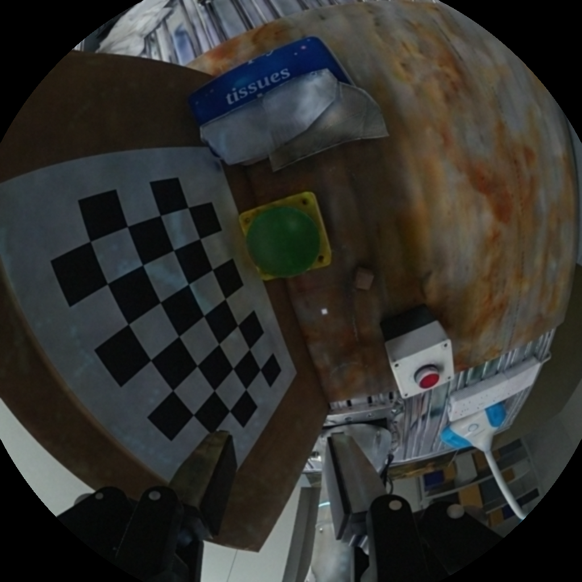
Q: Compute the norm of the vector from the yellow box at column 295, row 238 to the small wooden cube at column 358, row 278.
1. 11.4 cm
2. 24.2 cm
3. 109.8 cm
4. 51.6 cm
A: 1
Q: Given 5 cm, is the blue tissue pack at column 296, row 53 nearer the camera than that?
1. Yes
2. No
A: 2
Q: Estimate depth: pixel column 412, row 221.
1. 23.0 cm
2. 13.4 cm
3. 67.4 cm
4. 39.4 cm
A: 1
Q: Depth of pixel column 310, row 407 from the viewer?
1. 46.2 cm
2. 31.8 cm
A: 2
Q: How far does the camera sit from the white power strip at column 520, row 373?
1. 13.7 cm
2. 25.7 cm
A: 2
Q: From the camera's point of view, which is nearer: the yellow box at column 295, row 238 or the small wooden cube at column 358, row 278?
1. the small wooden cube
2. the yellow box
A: 2
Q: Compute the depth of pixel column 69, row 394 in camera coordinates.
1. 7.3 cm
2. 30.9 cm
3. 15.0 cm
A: 1
